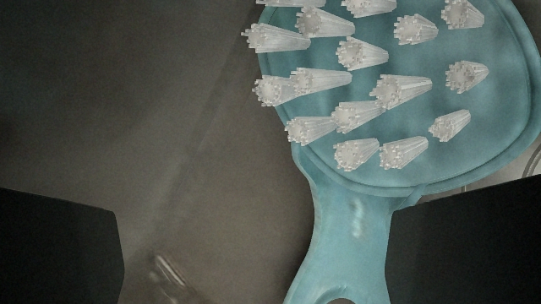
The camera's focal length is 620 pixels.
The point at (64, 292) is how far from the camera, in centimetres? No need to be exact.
6 centimeters.
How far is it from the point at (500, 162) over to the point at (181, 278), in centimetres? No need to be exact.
10 centimeters.
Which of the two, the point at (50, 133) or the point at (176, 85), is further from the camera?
The point at (176, 85).
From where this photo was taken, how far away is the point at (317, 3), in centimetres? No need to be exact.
9 centimeters.
